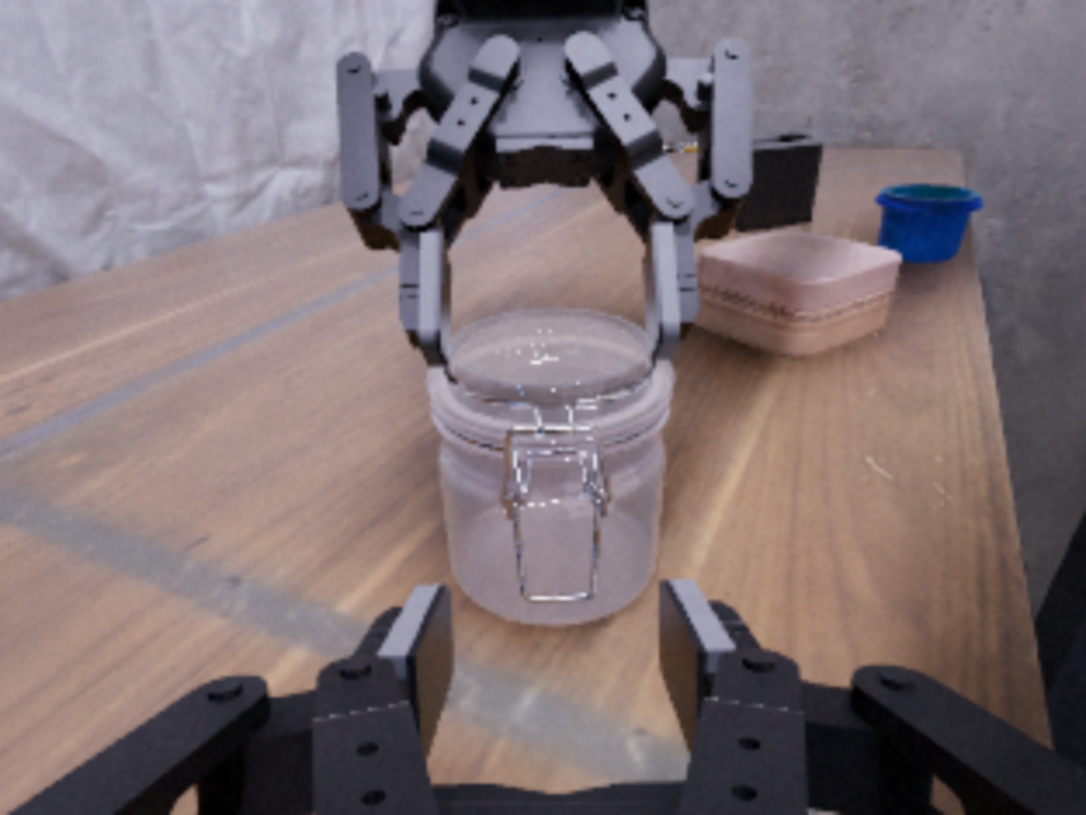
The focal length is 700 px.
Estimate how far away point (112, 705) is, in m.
0.218
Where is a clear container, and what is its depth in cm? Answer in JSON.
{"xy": [577, 404], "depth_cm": 19.8}
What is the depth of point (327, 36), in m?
0.845
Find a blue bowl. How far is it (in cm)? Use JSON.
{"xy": [931, 230], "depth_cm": 57.5}
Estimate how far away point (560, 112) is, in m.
0.225
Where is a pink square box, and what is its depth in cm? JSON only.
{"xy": [771, 272], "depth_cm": 41.5}
